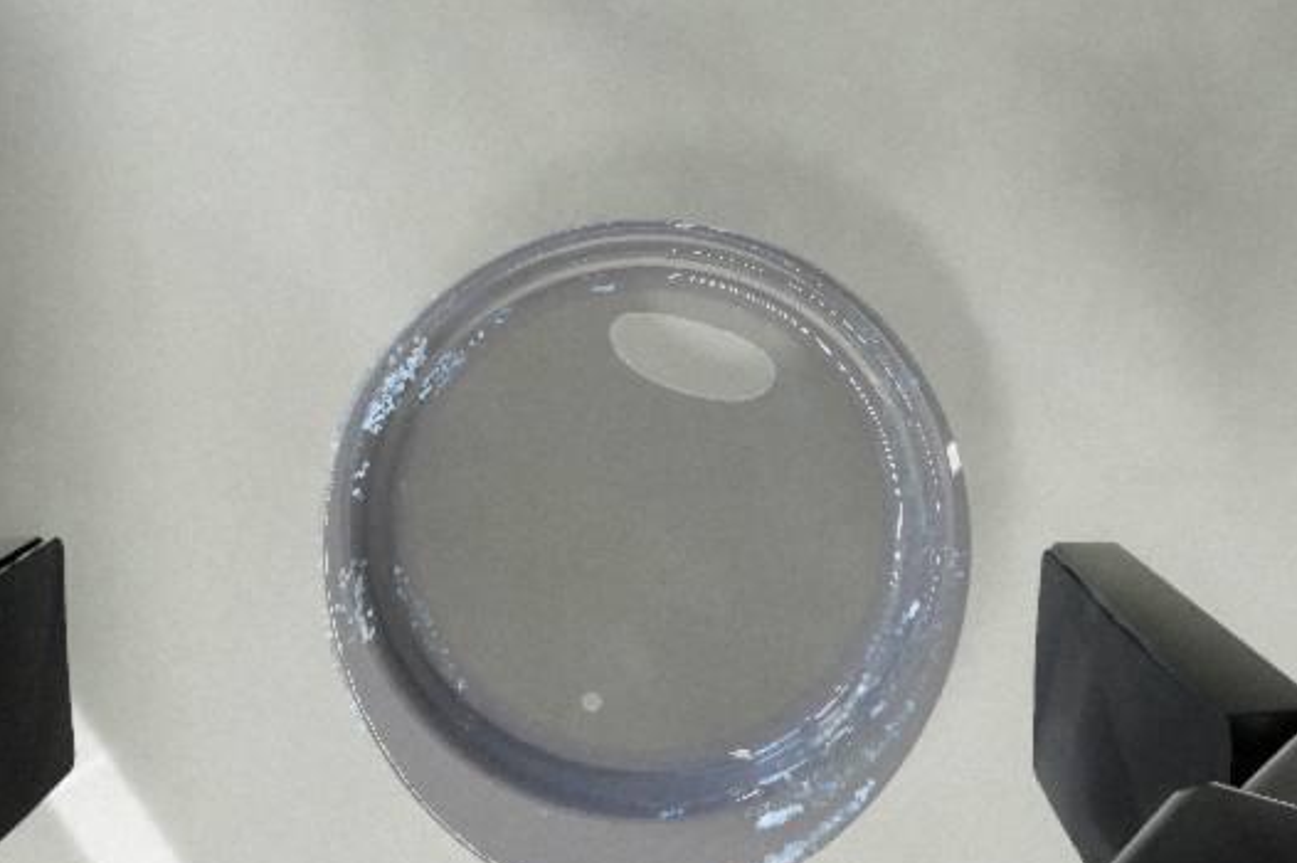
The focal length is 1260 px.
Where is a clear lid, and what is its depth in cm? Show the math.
Pixel: (459, 459)
Opposite edges: (406, 318), (879, 791)
Span in pixels = sqrt((879 - 406)^2 + (791 - 318)^2) = 669 px
Real span ≈ 7.9 cm
Depth = focal length * real span / span in pixels = 1260 * 7.9 / 669 = 14.9 cm
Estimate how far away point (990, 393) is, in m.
0.16
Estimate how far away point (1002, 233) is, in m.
0.16
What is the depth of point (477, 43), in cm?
15.5
